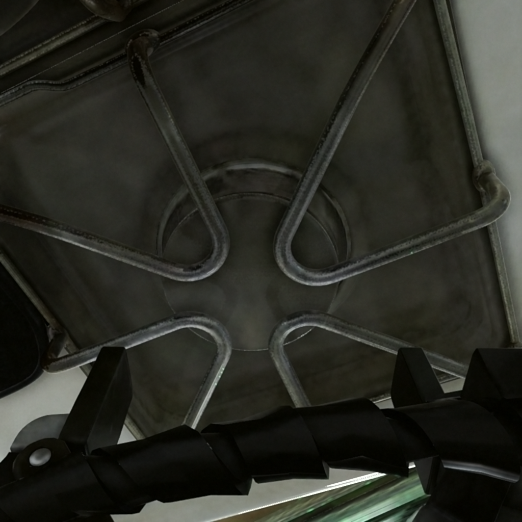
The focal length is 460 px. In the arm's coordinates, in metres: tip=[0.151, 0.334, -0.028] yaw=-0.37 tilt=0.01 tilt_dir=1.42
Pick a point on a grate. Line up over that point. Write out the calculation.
Grate: at (500, 201)
Spot straight below the gripper: (262, 271)
Error right in the image ≈ 0.089 m
Error up in the image ≈ 0.039 m
Image right, in the arm's axes = (cos(yaw), sin(yaw)) = (cos(-0.37), sin(-0.37)) = (0.932, -0.362)
Image up, in the arm's axes = (-sin(yaw), cos(yaw)) = (0.362, 0.932)
Move = error right × image right + error up × image up = 0.089 × (0.932, -0.362) + 0.039 × (0.362, 0.932) = (0.097, 0.004) m
Goal = tip + move = (0.151, 0.334) + (0.097, 0.004) = (0.248, 0.338) m
Distance to move = √(0.097² + 0.004²) = 0.097 m
Lined up before moving (within 0.02 m)? 0.097 ≥ 0.02, so no
